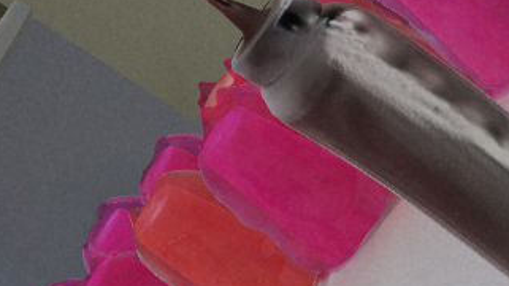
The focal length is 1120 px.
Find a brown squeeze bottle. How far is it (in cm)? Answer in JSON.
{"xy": [501, 162], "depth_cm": 45.9}
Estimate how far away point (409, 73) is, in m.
0.44
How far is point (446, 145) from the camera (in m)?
0.45
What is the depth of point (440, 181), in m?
0.46
